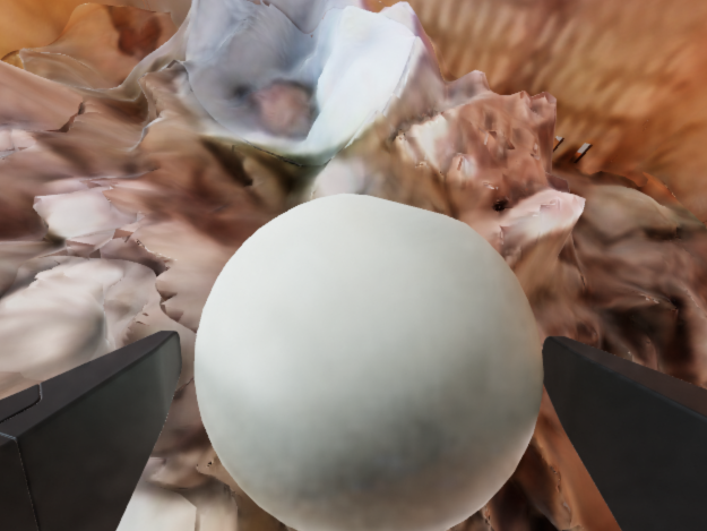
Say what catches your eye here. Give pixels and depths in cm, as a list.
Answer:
- white onion [388,396]: 7.3 cm

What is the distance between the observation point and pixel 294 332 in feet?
0.249

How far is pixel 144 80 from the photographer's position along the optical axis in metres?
0.169

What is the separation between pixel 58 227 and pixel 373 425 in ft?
0.357

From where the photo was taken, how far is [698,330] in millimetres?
182

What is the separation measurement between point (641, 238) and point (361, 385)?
0.212m

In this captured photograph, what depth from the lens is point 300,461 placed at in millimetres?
75

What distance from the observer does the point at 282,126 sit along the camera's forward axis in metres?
0.193

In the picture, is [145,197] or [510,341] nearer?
[510,341]

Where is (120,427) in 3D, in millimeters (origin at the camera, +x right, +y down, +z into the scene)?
(-42, 29, 81)

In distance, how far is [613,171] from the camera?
278mm

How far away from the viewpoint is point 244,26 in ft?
0.627

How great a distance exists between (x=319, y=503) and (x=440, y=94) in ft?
0.526

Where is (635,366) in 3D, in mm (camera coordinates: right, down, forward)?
(54, 19, 92)

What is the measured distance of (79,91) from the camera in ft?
0.595

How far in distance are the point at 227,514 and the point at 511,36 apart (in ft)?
0.723

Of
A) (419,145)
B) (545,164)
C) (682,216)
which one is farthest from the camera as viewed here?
(682,216)

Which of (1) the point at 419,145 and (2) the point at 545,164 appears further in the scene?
(2) the point at 545,164
